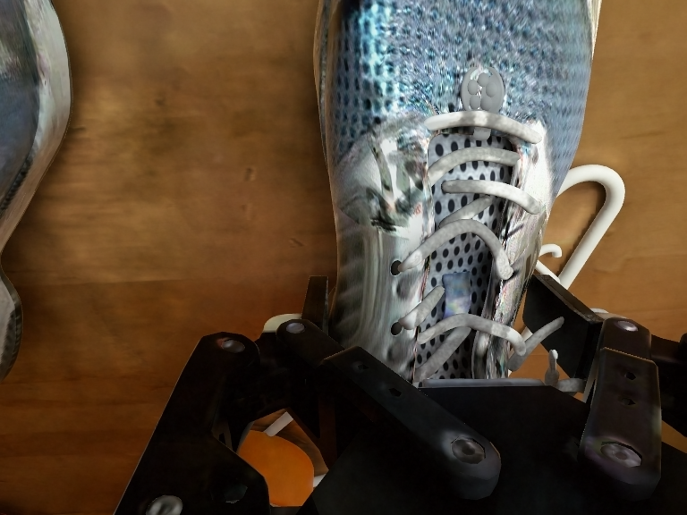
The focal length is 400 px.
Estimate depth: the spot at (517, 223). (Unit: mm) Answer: 125 millimeters.
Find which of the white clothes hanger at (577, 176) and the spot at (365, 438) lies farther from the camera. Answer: The white clothes hanger at (577, 176).
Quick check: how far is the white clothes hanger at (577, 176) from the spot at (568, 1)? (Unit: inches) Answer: 4 inches.
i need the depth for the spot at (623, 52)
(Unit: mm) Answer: 169 millimeters.
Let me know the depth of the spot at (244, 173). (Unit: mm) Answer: 196 millimeters.
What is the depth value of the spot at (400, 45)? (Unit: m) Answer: 0.11 meters.
